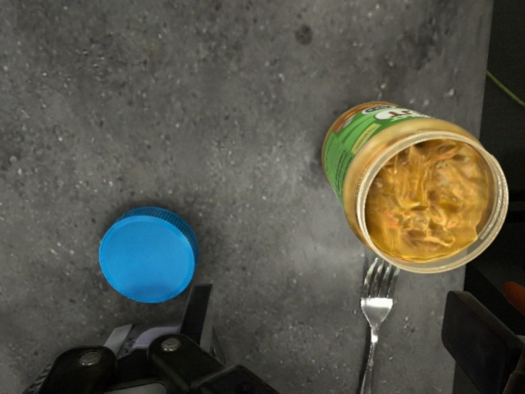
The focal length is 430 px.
[request] From the wrist camera, does the blue jar lid show up left or right of the gripper?
[reply] Left.
[request] How far would my fingertips travel in a straight line to get to the peanut butter jar @ (385, 197)?
[reply] Around 6.5 centimeters.
[request] Find the distance between the silver fork and the camera.
[reply] Around 34.3 centimeters.
[request] how far in front of the tool tip is the blue jar lid, along the approach
[reply] Around 14.5 centimeters.
[request] how far sideways is the silver fork from the tool tip
[reply] 7.3 centimeters right.
